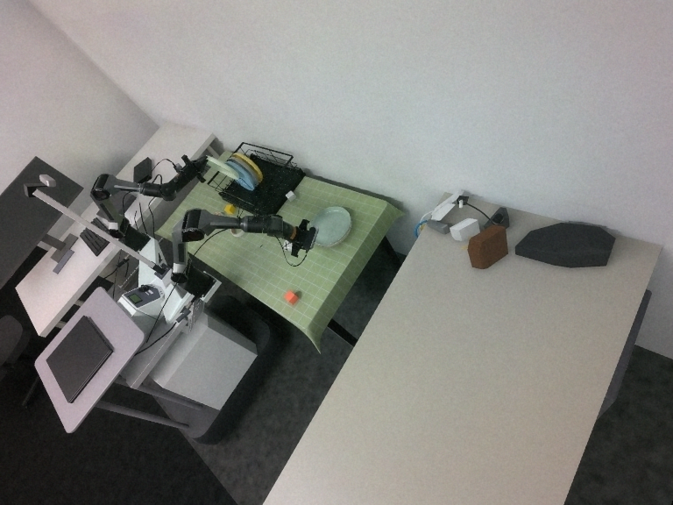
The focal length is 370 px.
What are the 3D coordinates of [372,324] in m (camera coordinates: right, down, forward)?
(0.113, 0.224, 1.146)

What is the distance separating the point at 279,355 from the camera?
2.018 metres

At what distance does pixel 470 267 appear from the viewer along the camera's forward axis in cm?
110.6

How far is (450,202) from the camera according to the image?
46.70 inches

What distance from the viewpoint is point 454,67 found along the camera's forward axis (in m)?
0.826

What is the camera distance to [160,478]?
2.016 meters

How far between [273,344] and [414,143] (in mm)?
1294

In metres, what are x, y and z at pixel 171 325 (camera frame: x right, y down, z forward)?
(-0.712, 0.315, 1.592)

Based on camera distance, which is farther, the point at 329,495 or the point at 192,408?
the point at 192,408

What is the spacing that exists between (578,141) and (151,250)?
177.7 centimetres

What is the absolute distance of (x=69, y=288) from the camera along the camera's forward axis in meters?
1.967

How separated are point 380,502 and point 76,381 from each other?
1.228 metres

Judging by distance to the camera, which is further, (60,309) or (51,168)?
(51,168)

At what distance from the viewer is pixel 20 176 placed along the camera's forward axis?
196.5 centimetres

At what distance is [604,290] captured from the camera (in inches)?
36.56

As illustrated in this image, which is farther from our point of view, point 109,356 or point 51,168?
point 51,168

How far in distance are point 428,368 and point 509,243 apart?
0.439 metres

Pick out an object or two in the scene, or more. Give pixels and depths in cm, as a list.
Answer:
- brown box (479, 253): 101.3 cm
- black angular block (570, 241): 95.3 cm
- power strip (441, 210): 116.5 cm
- white angular box (459, 230): 111.2 cm
- pale green plate (331, 223): 152.1 cm
